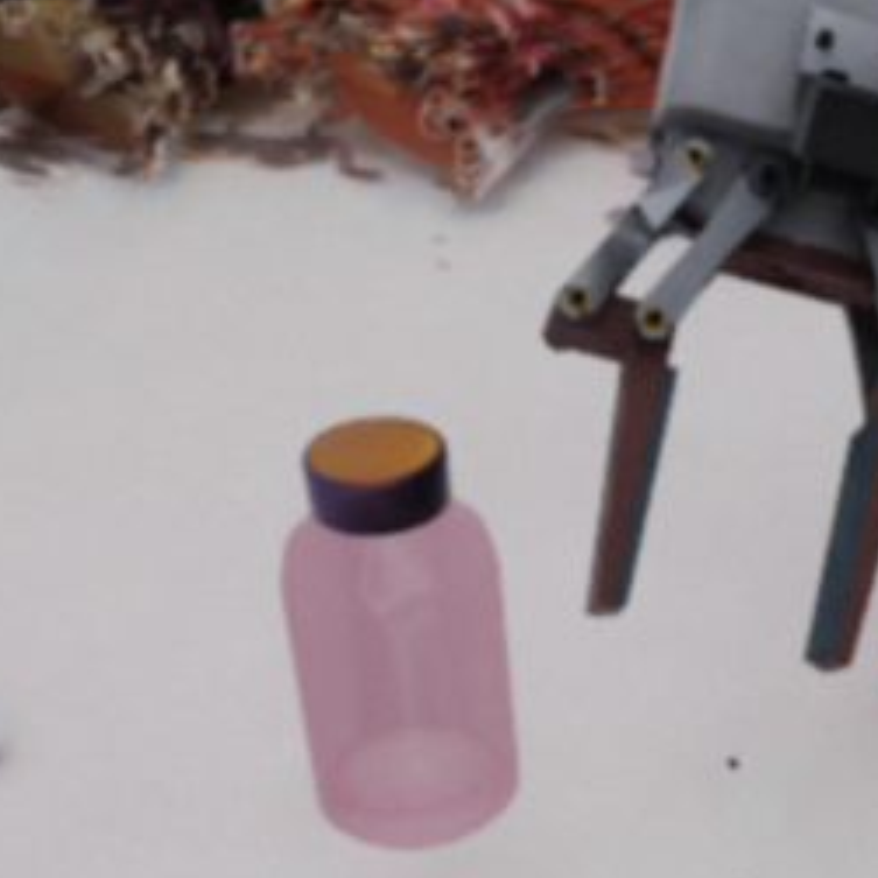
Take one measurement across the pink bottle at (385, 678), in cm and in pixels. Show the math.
Real size ≈ 9.4 cm
Edges: (298, 687), (510, 666)
Size in the image = √((510 - 298)² + (687 - 666)²) = 213 px
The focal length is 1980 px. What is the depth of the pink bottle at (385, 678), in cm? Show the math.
Distance from the camera = focal length × real size / size in the image = 1980 × 9.4 / 213 = 87.4 cm
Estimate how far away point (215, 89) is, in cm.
166.2
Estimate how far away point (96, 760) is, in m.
0.971
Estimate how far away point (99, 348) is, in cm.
135.1
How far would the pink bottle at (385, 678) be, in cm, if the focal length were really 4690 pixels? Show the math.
Distance from the camera = focal length × real size / size in the image = 4690 × 9.4 / 213 = 207.0 cm
